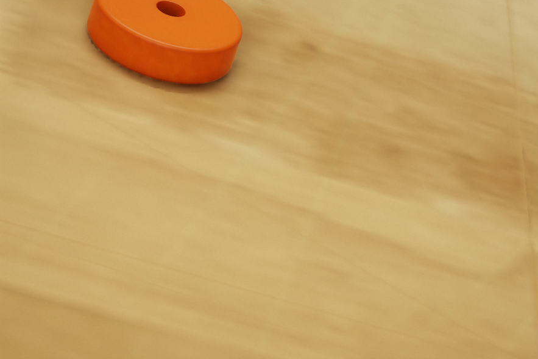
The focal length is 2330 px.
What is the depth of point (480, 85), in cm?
60.3
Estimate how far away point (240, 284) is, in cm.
48.9
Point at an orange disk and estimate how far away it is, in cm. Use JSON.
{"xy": [138, 34], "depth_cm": 54.7}
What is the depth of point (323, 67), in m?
0.58
